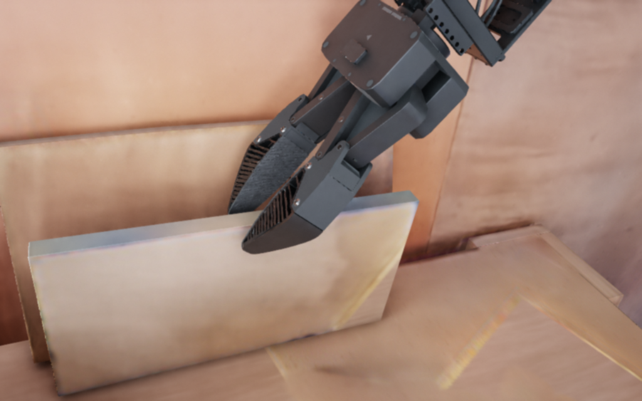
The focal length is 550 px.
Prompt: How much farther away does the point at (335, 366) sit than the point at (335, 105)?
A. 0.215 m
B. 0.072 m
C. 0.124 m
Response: B. 0.072 m

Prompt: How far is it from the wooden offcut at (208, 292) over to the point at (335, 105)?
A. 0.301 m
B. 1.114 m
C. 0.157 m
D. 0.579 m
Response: C. 0.157 m

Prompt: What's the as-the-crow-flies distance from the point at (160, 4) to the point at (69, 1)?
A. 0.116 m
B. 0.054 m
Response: B. 0.054 m

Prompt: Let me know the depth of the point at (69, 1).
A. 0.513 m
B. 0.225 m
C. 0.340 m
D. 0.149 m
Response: C. 0.340 m

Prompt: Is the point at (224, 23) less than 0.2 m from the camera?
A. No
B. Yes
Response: A. No

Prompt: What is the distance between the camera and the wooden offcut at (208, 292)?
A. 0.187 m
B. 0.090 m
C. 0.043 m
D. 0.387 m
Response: D. 0.387 m

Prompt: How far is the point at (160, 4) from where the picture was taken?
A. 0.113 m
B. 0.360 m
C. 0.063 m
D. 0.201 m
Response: B. 0.360 m

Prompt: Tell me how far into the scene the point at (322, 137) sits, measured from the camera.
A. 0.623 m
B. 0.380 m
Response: B. 0.380 m

